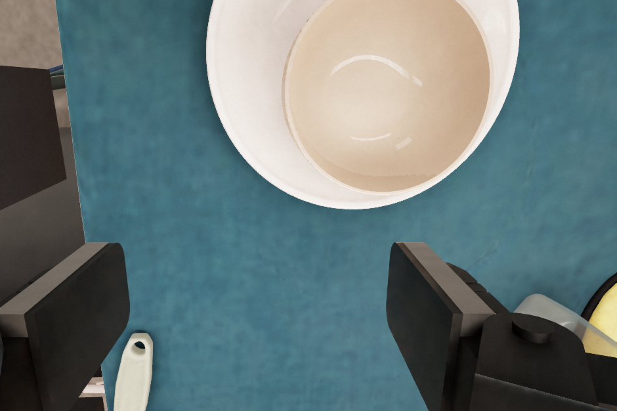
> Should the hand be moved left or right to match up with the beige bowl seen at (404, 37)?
right
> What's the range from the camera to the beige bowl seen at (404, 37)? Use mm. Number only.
274
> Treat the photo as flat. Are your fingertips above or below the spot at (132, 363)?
above
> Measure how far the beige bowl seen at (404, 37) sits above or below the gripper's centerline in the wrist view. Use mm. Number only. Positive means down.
-78
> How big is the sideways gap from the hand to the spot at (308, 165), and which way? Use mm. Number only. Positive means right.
+26
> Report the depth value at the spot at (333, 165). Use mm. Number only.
273
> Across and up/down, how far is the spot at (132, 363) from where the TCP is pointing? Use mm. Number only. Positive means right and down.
(-121, +178)
